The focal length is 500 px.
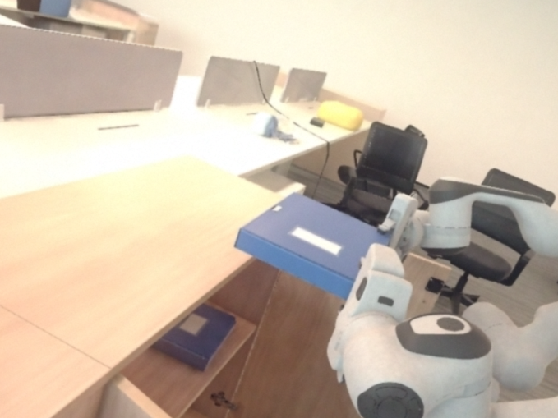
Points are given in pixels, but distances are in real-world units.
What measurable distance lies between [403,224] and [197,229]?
451 mm

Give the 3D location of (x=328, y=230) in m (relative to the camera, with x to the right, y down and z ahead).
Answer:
(0.096, 0.042, 0.978)

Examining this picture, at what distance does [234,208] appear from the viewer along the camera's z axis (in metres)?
1.227

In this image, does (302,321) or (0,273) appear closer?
(0,273)

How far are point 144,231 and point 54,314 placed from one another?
31.6cm

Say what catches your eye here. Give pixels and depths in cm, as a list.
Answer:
- blue file box [311,244]: 88.3 cm

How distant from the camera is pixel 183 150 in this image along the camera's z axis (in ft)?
6.811

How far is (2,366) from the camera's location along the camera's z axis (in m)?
0.550

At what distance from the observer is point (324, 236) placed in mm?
937

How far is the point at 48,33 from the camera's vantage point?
68.13 inches

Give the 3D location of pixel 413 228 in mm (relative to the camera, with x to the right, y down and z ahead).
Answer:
(309, 45, 1149)

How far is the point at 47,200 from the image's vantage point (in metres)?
0.944

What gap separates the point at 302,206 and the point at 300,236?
6.62 inches

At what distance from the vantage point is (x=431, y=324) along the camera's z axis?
60.2cm

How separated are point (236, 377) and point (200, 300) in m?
0.889

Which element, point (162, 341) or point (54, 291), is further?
point (162, 341)

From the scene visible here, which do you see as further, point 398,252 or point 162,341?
point 162,341

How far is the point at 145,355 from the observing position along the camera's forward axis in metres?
1.254
